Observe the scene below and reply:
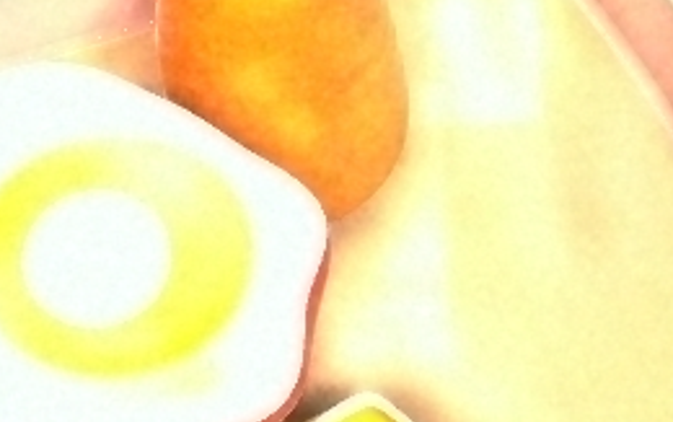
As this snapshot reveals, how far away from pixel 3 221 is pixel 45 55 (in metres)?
0.046

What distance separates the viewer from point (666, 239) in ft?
0.537

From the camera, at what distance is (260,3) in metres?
0.148

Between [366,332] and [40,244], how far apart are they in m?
0.045

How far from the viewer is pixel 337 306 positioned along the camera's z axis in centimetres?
16.2

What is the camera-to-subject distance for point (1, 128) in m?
0.145

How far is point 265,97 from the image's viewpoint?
0.500 ft

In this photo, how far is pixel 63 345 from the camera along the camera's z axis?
0.440ft

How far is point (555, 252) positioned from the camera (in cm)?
16.3

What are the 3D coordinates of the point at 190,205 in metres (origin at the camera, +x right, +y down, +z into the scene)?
(-0.017, -0.001, 0.142)

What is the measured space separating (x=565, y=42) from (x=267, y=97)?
4.7 centimetres

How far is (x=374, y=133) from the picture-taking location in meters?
0.161

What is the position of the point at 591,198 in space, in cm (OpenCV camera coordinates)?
(3.3, -0.2, 16.6)
